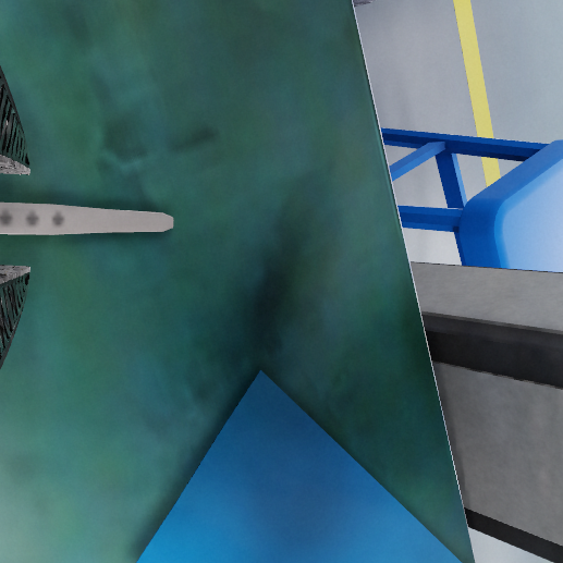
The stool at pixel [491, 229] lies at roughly 85.4cm from the camera.
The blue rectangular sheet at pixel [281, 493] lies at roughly 28.2cm from the camera.
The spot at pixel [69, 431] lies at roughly 22.6cm from the camera.
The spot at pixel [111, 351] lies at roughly 23.3cm from the camera.
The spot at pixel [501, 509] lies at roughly 41.4cm from the camera.
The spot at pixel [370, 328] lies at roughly 31.1cm from the camera.
